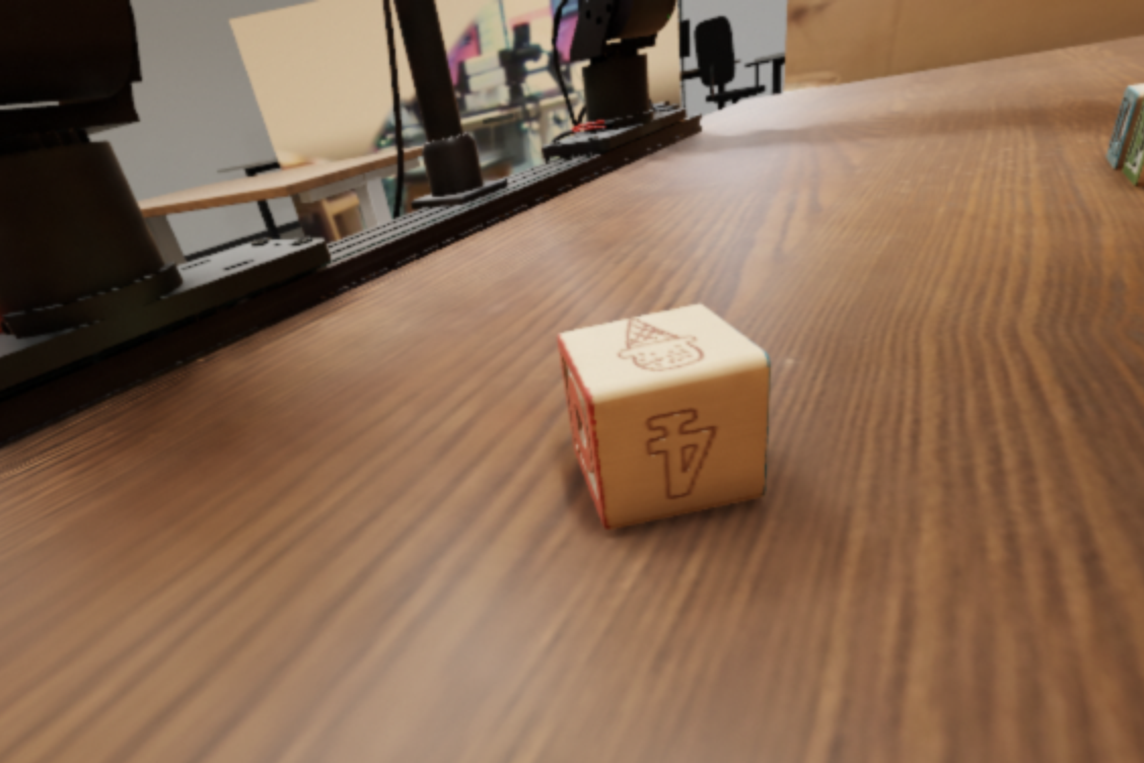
the toy block located at (684,374) width (real) - 37mm
